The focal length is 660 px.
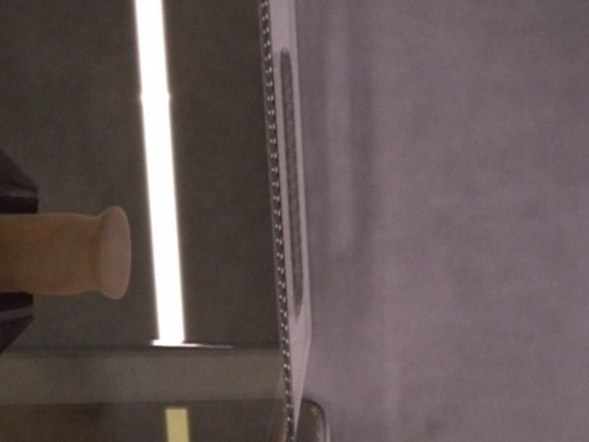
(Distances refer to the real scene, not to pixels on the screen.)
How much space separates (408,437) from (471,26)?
0.166m

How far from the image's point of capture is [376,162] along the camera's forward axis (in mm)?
248

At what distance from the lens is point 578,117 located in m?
0.237

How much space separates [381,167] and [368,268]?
0.134 feet

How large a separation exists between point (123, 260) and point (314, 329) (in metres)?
0.128

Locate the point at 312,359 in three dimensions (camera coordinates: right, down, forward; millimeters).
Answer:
(7, 57, 269)

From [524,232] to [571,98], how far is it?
0.052m

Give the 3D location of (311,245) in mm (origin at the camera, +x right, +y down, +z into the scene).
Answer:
(7, 9, 258)

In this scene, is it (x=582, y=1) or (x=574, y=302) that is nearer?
(x=582, y=1)

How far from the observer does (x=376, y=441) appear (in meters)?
0.276

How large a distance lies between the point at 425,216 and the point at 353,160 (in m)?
0.035

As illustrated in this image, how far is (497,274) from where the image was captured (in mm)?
254

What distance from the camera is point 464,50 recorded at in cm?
23.5

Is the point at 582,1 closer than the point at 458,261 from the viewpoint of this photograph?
Yes

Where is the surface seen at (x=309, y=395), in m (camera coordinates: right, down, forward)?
(0.007, 0.072, 0.273)

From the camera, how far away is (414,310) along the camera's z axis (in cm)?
26.0

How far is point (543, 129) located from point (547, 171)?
1.6 centimetres

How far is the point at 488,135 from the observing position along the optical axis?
0.792 ft

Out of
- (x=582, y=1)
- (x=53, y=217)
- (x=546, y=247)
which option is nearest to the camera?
(x=53, y=217)

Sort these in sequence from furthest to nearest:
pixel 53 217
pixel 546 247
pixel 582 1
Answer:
pixel 546 247, pixel 582 1, pixel 53 217

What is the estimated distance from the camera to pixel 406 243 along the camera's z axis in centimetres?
25.4

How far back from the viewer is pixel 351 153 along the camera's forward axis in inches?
9.76

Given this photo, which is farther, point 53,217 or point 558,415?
point 558,415
